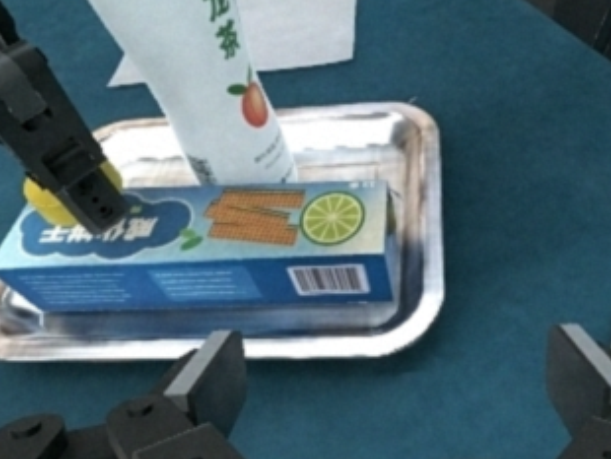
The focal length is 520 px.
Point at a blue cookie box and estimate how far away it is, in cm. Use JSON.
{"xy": [180, 233], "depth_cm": 26.8}
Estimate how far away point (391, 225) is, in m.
0.255
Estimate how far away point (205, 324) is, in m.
0.289
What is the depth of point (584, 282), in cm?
27.8
